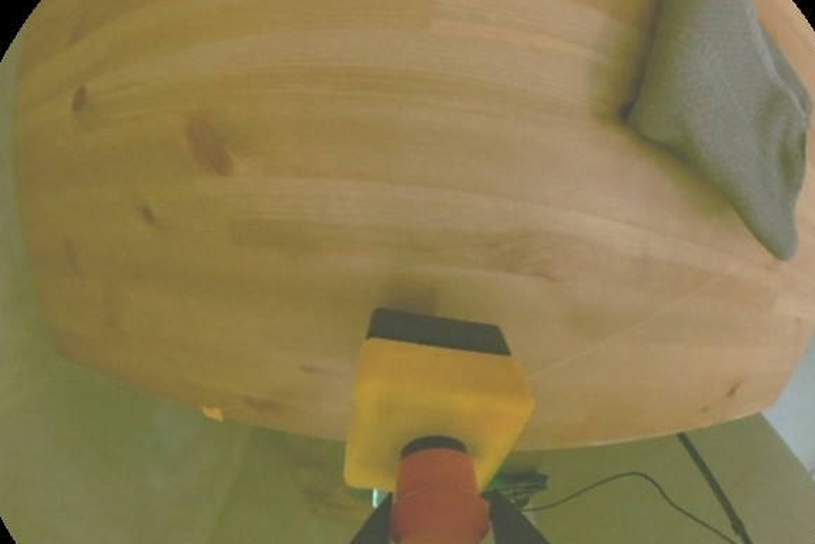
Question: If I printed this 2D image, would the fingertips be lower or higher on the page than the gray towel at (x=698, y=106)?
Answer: lower

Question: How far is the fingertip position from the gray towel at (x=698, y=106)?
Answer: around 23.2 cm

